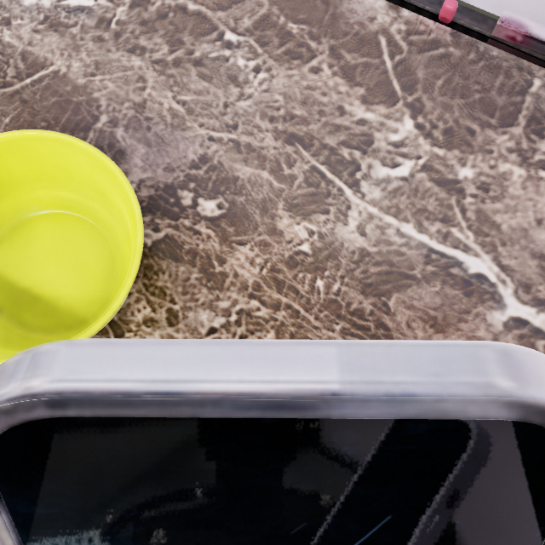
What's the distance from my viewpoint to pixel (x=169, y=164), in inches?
14.2 inches.
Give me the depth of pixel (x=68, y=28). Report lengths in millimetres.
385 millimetres.
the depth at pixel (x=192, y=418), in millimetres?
69 millimetres.
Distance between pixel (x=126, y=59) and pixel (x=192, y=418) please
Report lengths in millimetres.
350 millimetres.
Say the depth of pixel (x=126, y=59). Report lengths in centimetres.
37.9 centimetres.
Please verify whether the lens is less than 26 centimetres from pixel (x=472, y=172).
No.
